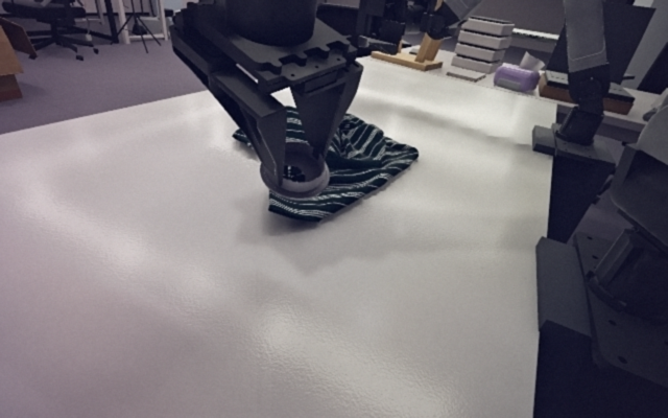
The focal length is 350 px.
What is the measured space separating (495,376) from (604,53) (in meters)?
0.645

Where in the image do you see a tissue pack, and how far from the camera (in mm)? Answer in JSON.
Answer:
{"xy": [505, 78], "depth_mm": 1161}

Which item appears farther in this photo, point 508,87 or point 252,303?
point 508,87

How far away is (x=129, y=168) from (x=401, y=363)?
0.405 meters

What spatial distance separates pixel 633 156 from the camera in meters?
0.273

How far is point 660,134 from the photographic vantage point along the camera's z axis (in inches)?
9.87

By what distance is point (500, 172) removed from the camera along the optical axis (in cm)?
58.5

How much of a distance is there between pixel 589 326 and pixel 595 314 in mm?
13

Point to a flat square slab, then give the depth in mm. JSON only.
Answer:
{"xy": [474, 74], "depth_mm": 1262}

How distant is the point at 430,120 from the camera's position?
0.779 metres

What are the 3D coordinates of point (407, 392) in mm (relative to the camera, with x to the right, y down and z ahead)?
(52, 130, 245)

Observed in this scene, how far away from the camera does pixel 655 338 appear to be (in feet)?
0.937

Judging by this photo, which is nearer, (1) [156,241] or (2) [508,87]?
(1) [156,241]

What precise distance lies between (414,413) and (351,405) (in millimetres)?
44

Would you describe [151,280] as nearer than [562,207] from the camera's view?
Yes

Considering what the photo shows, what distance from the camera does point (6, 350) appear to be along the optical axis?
23.5 centimetres

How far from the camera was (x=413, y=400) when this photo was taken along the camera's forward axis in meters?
0.241

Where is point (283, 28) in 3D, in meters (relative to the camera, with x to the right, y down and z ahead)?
(-0.030, -0.106, 0.204)

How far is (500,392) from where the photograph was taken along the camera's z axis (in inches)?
10.00
